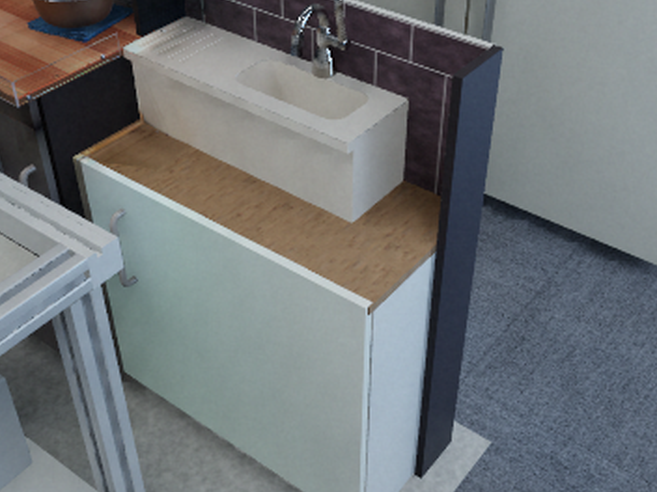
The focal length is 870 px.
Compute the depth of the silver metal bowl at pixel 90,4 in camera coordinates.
114.5cm
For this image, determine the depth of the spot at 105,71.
114.0cm
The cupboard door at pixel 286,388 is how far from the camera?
112.8cm
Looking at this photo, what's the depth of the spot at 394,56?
101.7cm
